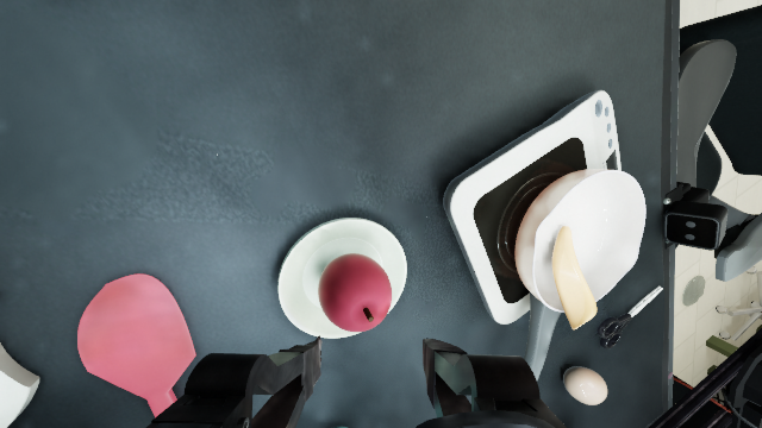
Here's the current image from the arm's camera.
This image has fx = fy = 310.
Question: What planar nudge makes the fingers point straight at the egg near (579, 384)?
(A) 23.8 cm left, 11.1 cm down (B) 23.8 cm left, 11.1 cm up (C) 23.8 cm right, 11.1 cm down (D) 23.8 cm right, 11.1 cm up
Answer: (C)

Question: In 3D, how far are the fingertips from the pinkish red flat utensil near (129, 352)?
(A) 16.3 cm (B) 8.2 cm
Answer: (A)

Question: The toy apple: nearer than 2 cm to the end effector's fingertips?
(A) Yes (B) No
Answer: (B)

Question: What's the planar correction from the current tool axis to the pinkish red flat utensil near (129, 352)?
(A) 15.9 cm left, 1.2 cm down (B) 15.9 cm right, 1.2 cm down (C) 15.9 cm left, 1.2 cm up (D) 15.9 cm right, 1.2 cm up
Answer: (A)

